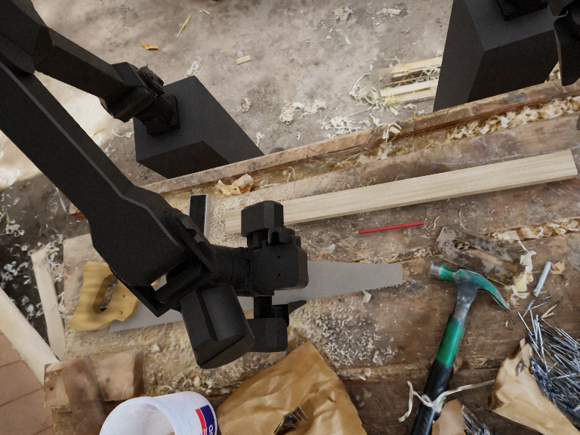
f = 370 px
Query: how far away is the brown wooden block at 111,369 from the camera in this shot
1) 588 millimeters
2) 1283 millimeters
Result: 1)
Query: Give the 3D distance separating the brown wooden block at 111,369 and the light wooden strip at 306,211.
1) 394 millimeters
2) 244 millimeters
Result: 1)
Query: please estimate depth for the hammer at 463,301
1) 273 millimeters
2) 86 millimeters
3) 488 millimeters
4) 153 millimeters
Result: 3)
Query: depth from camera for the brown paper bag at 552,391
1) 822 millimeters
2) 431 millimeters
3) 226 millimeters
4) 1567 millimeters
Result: 2)
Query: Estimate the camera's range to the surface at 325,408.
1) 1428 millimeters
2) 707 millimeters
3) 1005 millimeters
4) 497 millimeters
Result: 4)
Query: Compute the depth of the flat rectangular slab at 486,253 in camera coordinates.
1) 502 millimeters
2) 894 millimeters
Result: 1)
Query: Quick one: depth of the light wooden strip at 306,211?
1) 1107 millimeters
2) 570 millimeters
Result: 2)
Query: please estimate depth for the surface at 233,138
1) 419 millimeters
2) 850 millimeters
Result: 2)
